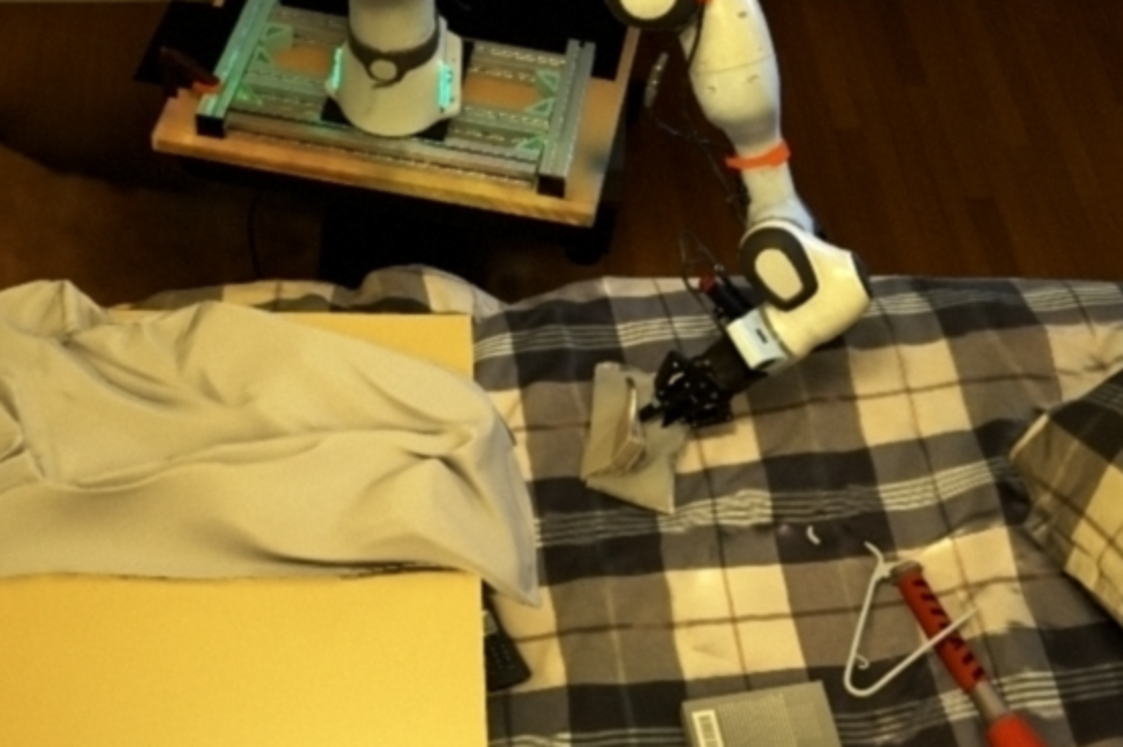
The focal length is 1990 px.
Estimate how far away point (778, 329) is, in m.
2.56
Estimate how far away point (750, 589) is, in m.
2.53
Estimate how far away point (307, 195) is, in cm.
272.5
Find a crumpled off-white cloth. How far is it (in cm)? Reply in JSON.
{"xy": [226, 451], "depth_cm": 203.0}
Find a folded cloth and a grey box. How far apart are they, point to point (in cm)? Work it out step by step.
Folded cloth: at (624, 390), depth ≈ 269.7 cm
Grey box: at (799, 735), depth ≈ 237.2 cm
Difference in the image plane ≈ 43.1 cm
Depth difference = 269.7 - 237.2 = 32.5 cm
Distance = sqrt(difference in the image plane^2 + depth difference^2) = sqrt(43.1^2 + 32.5^2) = 54.0 cm
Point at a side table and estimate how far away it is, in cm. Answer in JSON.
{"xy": [224, 670], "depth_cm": 189.9}
